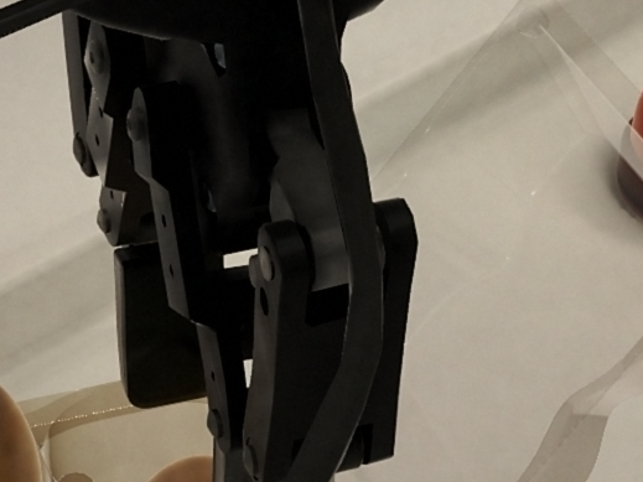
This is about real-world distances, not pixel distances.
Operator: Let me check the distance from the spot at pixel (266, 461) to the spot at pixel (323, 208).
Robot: roughly 0.050 meters
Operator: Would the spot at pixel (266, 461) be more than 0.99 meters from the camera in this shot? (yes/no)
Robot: no
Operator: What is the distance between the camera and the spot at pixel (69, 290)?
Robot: About 0.691 meters from the camera.
